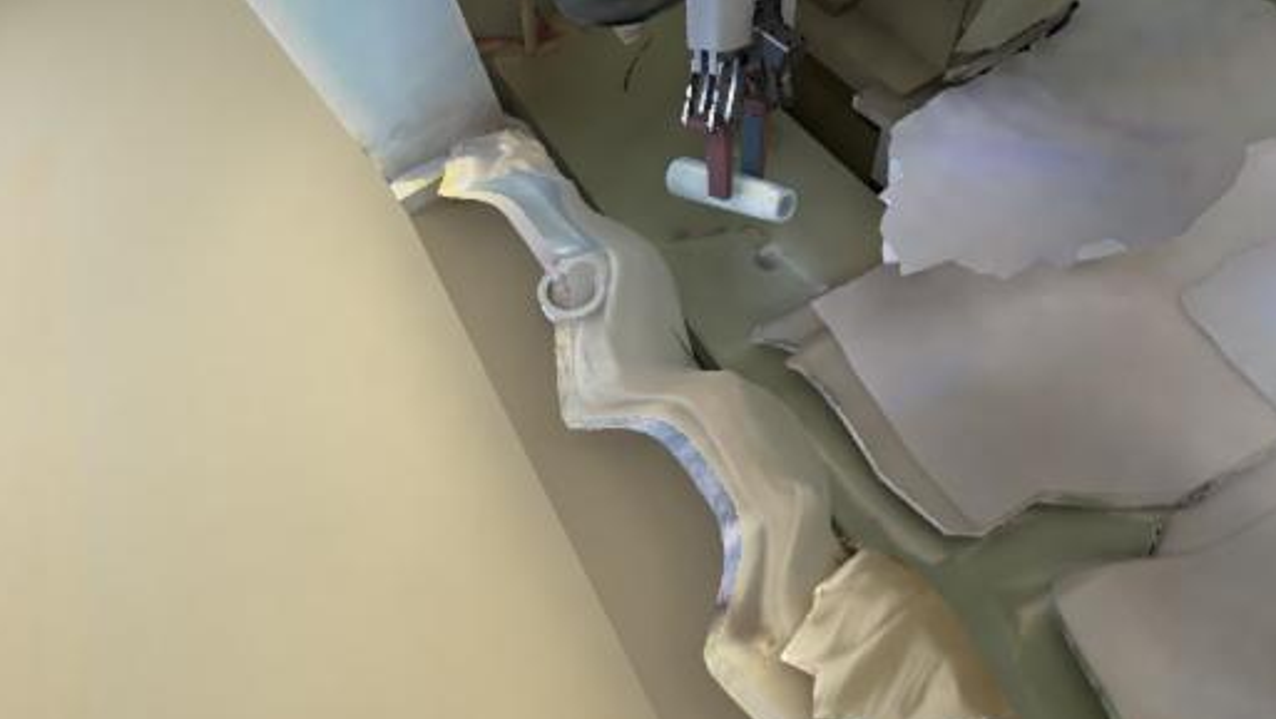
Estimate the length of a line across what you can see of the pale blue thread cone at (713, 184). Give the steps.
True size ≈ 11.9 cm
Opposite edges: (667, 171), (793, 209)
Apparent size = √((793 − 667)² + (209 − 171)²) = 132 px
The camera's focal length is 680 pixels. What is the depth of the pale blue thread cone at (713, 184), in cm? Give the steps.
Distance = focal length × true size / apparent size = 680 × 11.9 / 132 = 61.3 cm
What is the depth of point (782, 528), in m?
0.416
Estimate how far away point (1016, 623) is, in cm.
48.7
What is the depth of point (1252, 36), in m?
0.548
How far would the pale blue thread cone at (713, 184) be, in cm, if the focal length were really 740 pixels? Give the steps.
Distance = focal length × true size / apparent size = 740 × 11.9 / 132 = 66.7 cm
